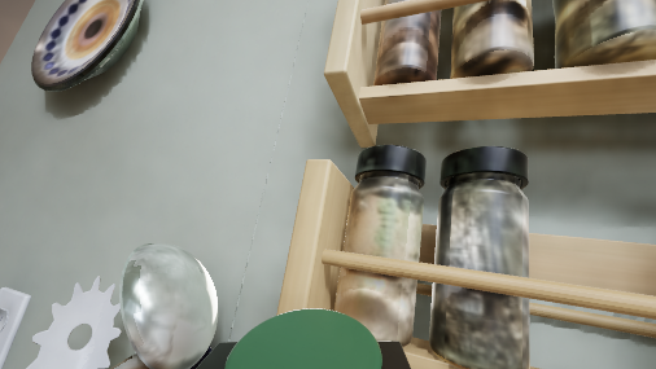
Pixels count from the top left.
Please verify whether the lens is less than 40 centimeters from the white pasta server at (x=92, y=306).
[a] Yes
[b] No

[a]

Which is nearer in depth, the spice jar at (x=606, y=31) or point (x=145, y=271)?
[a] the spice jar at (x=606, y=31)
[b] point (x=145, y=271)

[a]

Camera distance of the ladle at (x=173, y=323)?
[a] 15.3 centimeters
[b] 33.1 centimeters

[a]

